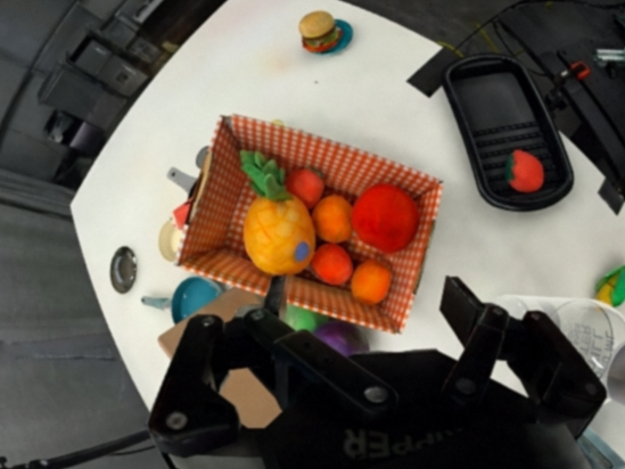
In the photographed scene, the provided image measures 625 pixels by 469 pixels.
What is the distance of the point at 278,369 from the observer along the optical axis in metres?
0.095

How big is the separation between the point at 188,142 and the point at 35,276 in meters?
1.172

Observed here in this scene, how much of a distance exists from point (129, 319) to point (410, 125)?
67.0cm

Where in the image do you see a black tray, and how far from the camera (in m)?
(518, 114), 0.372 m

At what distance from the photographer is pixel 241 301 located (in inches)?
17.34

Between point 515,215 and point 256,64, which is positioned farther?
point 256,64

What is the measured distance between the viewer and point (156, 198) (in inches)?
23.56

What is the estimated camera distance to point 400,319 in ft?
1.056

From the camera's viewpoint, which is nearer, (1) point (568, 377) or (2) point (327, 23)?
(1) point (568, 377)

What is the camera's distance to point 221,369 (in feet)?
0.350

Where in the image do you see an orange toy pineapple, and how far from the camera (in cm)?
[286, 244], 32.0 cm

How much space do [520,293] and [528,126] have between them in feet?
0.793

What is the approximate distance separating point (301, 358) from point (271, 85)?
0.563 metres

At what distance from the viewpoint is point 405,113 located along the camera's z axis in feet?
1.440

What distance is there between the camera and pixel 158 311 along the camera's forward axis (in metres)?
0.543

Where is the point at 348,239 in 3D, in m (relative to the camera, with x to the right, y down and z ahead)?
(0.048, 0.007, 0.405)

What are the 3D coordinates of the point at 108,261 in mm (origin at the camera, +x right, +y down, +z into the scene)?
(-495, 64, 632)

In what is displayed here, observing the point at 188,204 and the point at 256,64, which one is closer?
the point at 188,204

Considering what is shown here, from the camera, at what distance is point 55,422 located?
1.968 ft
